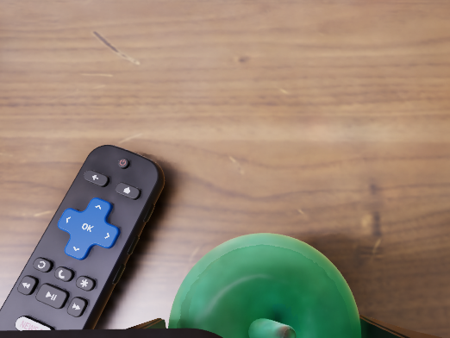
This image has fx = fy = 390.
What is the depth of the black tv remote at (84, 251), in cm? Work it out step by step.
Actual span ≈ 4.2 cm
Edge pixels: (45, 229), (122, 273)
Apparent span = √((122 − 45)² + (273 − 229)²) = 89 px
Depth = focal length × actual span ÷ apparent span = 390 × 4.2 ÷ 89 = 18.4 cm
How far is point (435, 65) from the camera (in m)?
0.24
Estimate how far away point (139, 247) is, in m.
0.20
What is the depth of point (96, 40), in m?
0.24
